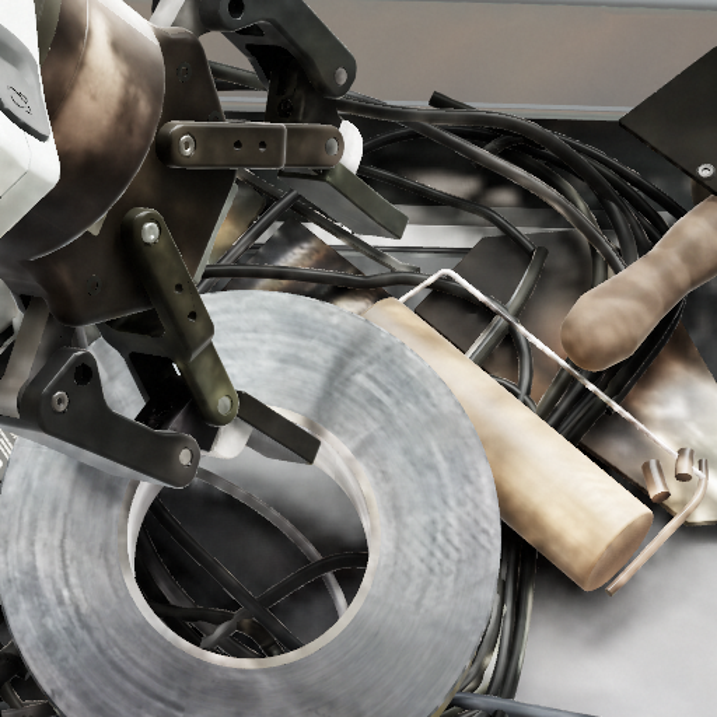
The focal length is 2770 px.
In this photo, of the surface at (x=591, y=185) and the surface at (x=279, y=20), the one closer to the camera is the surface at (x=279, y=20).
In this image, the depth of the tangled black cables at (x=534, y=175) is roughly 978 mm.
Looking through the camera, the surface at (x=245, y=210) is about 977 mm away.
A string stretched from the tangled black cables at (x=534, y=175) to the surface at (x=500, y=132) would measure 19 mm.
The scene depth at the surface at (x=139, y=401) is 851 mm.
The distance from the camera to the surface at (x=685, y=607) is 906 mm.
The direct distance between the surface at (x=279, y=20) and the surface at (x=591, y=185) works out to 262 mm.
